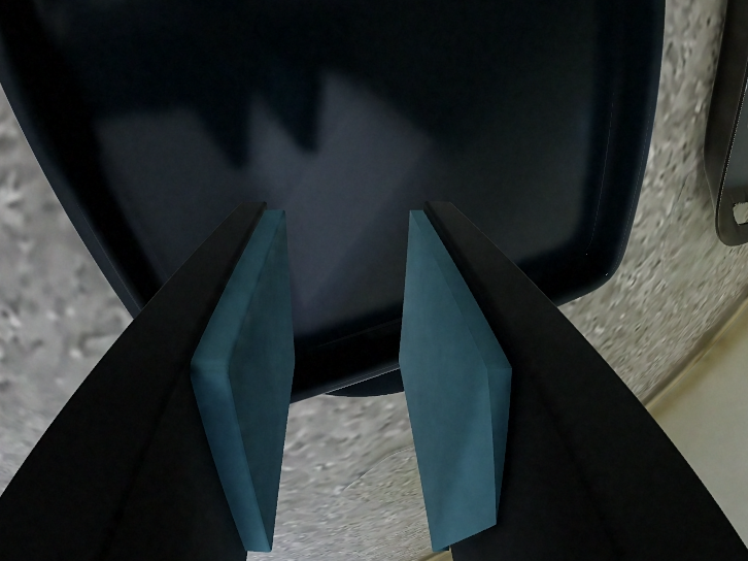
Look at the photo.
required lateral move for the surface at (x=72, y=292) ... Left
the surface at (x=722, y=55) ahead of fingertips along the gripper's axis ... 3.7 inches
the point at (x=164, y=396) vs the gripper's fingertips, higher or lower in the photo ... Lower
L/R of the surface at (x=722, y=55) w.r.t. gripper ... Right
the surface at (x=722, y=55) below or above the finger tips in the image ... Above
